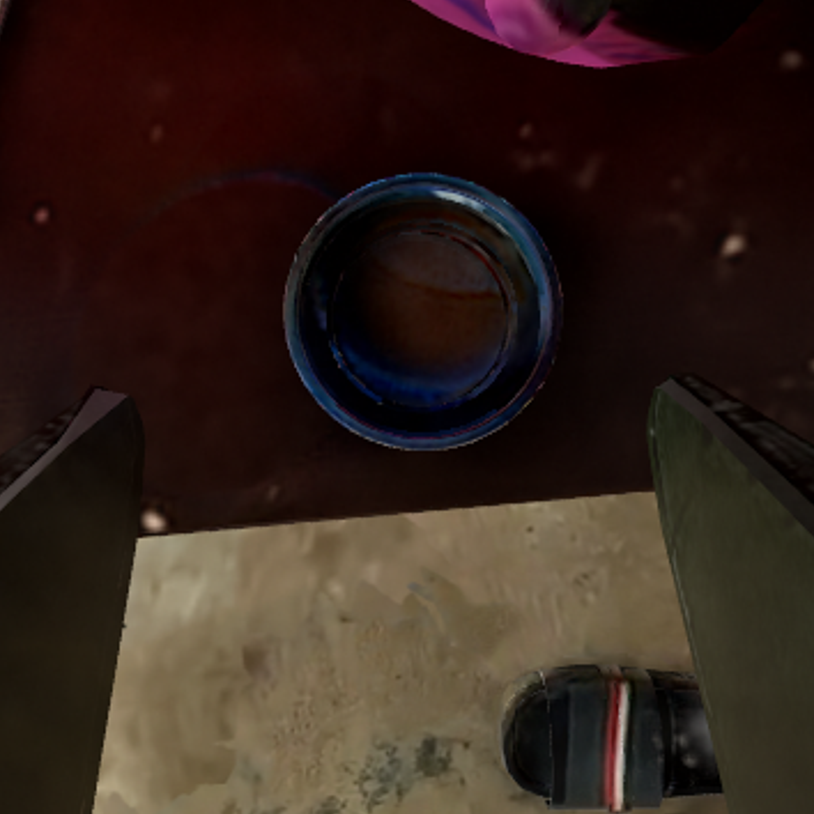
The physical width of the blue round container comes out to 42 mm.
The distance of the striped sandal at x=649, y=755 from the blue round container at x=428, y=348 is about 773 mm.
